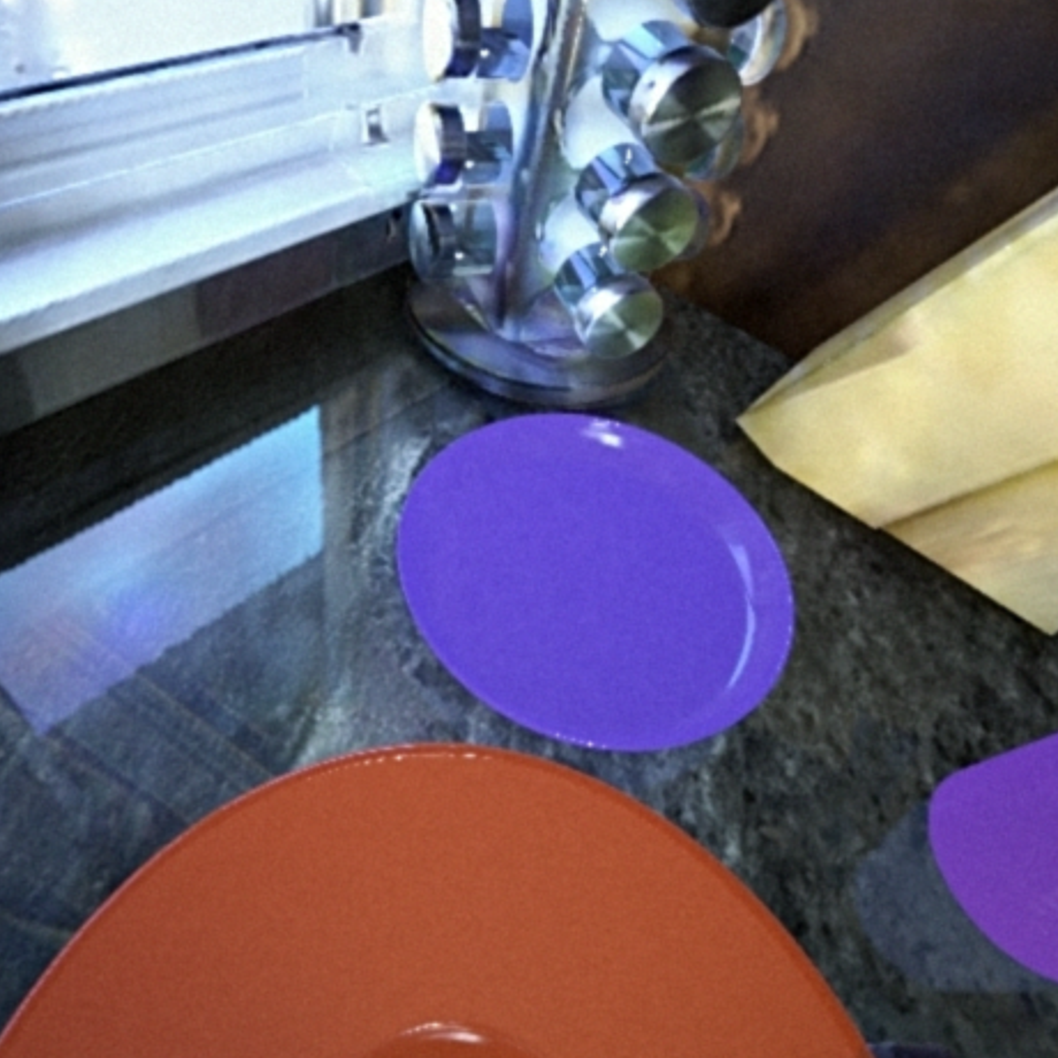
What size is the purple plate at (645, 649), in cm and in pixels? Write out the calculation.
True span ≈ 18.6 cm
Edge pixels: (409, 490), (779, 675)
Span in pixels = √((779 − 409)² + (675 − 490)²) = 414 px
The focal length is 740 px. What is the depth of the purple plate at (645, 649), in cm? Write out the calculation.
Distance from the camera = focal length × true span ÷ span in pixels = 740 × 18.6 ÷ 414 = 33.2 cm
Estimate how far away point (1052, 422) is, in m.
0.317
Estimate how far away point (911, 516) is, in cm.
38.6
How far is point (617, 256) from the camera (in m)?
0.365
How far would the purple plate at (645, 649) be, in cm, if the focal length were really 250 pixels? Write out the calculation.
Distance from the camera = focal length × true span ÷ span in pixels = 250 × 18.6 ÷ 414 = 11.2 cm
